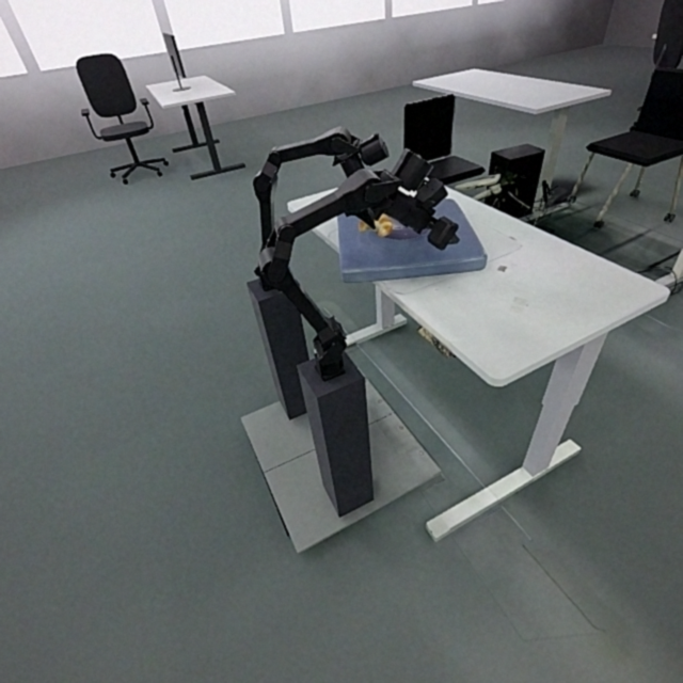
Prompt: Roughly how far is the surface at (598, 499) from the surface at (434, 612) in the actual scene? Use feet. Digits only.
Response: 2.4

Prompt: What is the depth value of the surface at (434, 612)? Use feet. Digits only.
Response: 4.2

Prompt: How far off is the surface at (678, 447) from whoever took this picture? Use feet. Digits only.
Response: 5.3

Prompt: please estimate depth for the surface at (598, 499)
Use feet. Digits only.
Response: 4.9

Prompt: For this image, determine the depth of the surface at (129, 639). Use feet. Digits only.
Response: 4.3

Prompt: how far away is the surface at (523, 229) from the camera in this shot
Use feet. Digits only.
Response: 4.6

